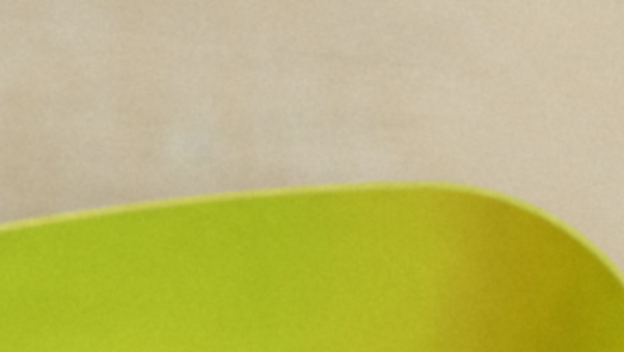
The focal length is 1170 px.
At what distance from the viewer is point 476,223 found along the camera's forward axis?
0.905 ft

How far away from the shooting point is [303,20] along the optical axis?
1.383 ft

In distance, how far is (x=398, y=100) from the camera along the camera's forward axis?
401 millimetres

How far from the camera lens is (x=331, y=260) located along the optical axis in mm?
280

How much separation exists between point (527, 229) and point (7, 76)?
0.20 meters

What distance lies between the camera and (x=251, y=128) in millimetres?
388

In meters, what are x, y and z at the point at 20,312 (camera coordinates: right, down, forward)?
(-0.068, 0.032, 0.268)

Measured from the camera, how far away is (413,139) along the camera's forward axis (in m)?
0.39

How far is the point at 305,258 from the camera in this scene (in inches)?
10.98

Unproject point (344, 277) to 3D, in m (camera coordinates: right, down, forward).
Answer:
(0.008, 0.025, 0.283)

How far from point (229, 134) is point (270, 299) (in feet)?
0.37

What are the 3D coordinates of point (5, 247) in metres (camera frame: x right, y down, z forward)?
(-0.068, 0.016, 0.257)

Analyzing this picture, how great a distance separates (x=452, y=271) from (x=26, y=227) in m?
0.10

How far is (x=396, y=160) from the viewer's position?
384 mm

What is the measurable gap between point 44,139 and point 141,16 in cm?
6.5

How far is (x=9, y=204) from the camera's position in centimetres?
36.1
